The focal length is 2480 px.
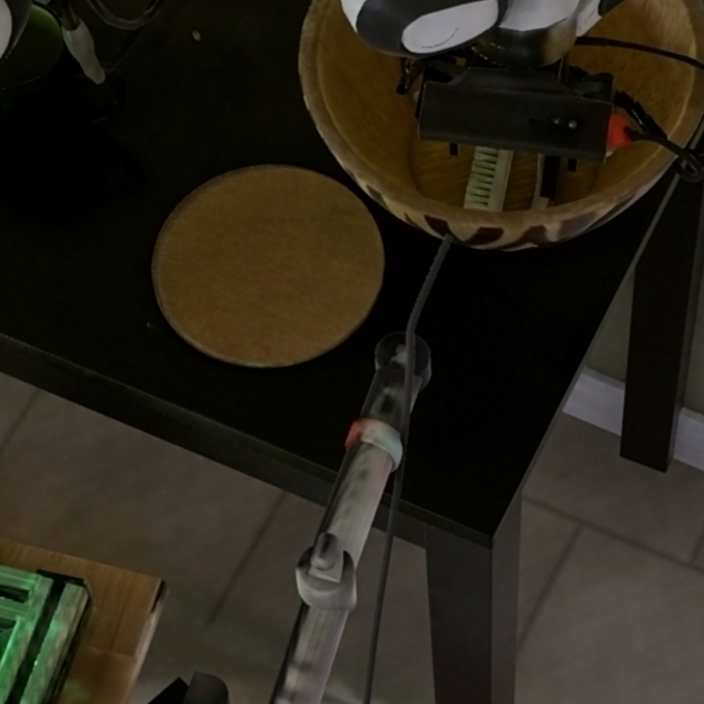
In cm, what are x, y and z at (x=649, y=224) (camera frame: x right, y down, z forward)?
(23.6, -10.1, 195.5)

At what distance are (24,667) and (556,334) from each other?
0.477 meters

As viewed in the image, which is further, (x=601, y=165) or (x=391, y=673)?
(x=391, y=673)

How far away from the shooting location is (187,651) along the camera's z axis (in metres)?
2.597

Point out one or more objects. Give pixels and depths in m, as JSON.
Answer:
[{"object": "round tan board", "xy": [303, 253], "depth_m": 1.946}]

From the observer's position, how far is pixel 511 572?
200.6 cm

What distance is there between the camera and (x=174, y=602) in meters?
2.625

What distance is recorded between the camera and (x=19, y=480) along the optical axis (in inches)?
106.52

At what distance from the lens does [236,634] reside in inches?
102.52

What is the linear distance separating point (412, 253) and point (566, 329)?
0.456 ft

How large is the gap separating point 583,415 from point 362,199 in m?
0.780

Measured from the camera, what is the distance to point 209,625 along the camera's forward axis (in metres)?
2.610

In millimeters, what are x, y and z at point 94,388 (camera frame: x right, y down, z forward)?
(-206, 29, 1985)

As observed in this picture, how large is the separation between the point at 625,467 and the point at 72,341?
36.12 inches

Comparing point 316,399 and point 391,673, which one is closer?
point 316,399

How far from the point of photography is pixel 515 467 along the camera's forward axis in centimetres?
185.6

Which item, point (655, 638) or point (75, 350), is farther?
point (655, 638)

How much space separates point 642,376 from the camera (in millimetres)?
2508
